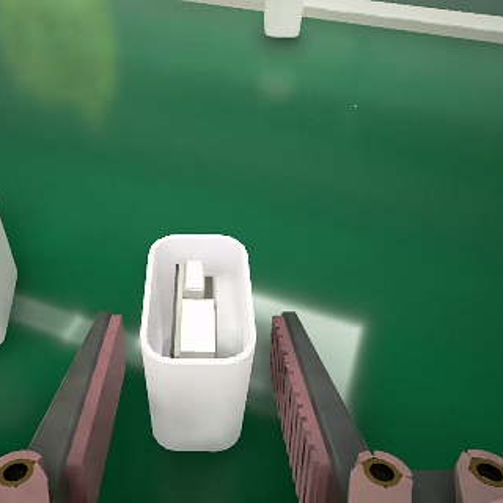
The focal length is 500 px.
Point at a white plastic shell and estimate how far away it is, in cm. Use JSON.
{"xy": [194, 403], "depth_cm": 12.3}
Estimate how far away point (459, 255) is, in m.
0.205
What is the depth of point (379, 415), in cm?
15.2
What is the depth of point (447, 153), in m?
0.262
